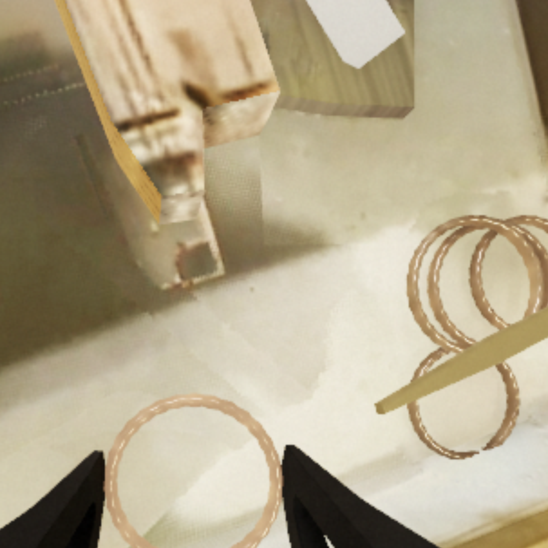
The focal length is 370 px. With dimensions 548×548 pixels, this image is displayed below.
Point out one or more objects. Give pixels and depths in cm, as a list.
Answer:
- copper ring (176,402): 10.1 cm
- olive-brown slab (292,26): 19.8 cm
- wooden bench block (160,58): 6.5 cm

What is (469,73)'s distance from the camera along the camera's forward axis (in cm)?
23.8

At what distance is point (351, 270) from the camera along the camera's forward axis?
0.192 meters

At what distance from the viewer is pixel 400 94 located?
8.21 inches

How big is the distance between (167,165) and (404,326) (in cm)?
16.0

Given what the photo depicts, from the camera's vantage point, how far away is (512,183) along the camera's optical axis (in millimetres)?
232

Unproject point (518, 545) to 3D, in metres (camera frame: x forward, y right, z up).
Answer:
(0.148, 0.093, -0.111)

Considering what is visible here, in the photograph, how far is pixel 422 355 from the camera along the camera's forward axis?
19.4 centimetres

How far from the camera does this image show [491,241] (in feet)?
0.698

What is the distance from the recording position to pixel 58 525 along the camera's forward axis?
5.5cm

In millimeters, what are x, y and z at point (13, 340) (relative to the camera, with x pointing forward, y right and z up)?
(130, -112, -29)

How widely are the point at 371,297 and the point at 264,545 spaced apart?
0.123m

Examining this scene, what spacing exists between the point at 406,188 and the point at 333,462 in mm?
135

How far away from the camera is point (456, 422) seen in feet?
0.627
